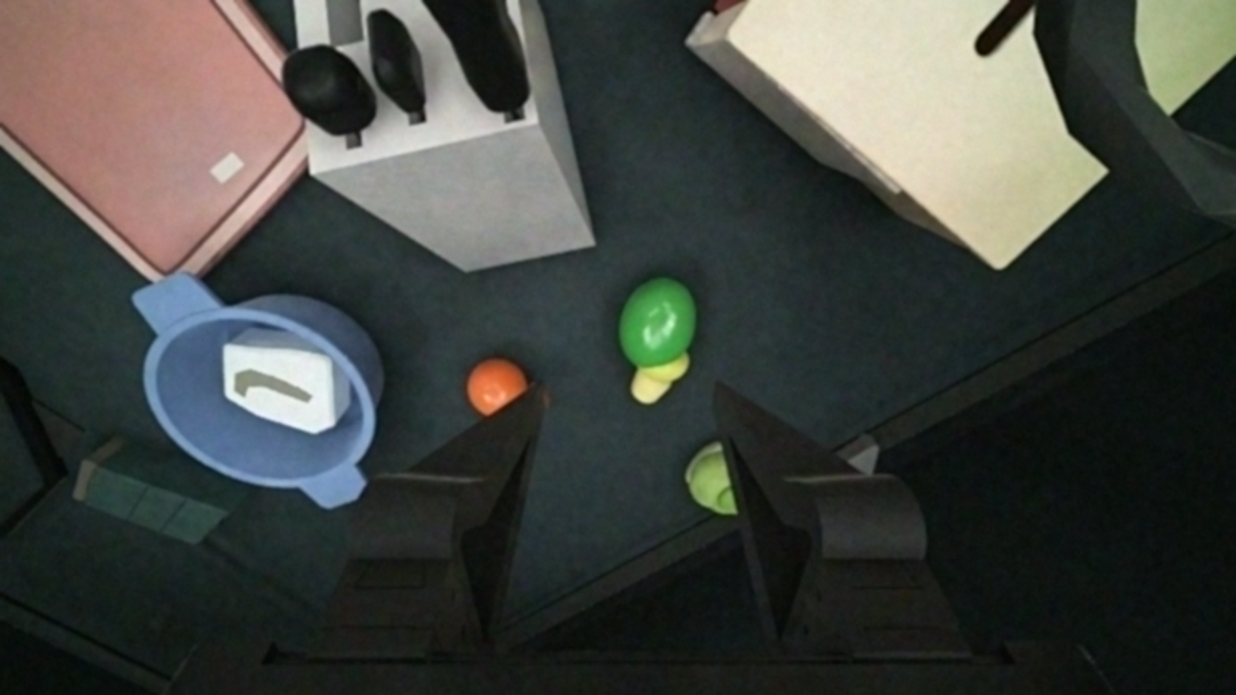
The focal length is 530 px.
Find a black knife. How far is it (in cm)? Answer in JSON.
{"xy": [321, 78], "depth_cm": 14.9}
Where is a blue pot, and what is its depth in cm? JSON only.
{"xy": [171, 364], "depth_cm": 28.0}
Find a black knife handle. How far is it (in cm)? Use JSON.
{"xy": [395, 39], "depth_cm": 15.2}
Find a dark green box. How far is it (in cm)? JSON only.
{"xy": [147, 478], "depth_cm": 33.4}
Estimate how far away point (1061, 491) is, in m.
0.34
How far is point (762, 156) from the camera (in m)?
0.28
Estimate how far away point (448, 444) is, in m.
0.13
